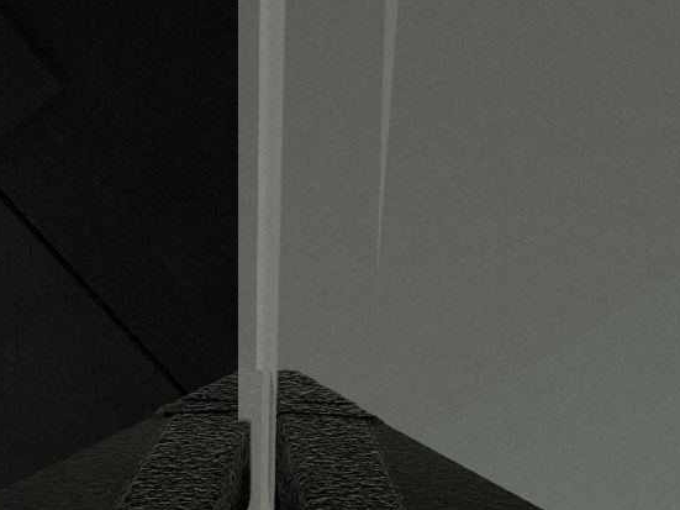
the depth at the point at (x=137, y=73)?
46.8 cm
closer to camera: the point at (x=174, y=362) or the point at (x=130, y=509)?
the point at (x=130, y=509)
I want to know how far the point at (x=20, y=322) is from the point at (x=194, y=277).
8.4 cm
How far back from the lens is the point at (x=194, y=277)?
51.6 cm
